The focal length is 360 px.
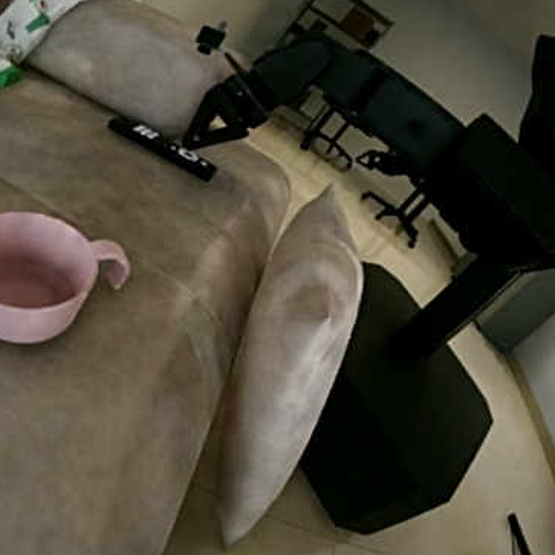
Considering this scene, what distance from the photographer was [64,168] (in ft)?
1.03

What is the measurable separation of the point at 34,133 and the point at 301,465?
698mm

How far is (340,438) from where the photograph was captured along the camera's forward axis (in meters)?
0.59

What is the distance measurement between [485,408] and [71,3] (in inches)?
51.44

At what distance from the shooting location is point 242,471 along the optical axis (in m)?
0.33

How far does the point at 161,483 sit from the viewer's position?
18.1 centimetres

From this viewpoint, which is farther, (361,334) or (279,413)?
(361,334)

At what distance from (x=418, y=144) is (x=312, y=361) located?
280 mm

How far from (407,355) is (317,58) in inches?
24.54

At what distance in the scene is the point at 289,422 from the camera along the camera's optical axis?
0.837 feet

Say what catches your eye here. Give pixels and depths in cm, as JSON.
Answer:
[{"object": "black remote control", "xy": [188, 158], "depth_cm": 45.0}, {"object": "pink container", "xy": [35, 292], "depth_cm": 19.5}, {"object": "beige pillow", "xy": [306, 323], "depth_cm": 21.2}]

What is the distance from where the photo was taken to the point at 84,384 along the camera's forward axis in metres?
0.18

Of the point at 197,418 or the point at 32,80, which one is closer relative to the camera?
the point at 197,418

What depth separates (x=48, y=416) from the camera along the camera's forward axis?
15.2 cm

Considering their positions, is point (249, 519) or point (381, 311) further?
point (381, 311)

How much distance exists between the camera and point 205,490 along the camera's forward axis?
53.4 cm

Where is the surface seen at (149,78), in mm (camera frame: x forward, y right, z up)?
(446, -179, 286)

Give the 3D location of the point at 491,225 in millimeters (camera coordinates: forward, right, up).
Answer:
(365, 243, 64)
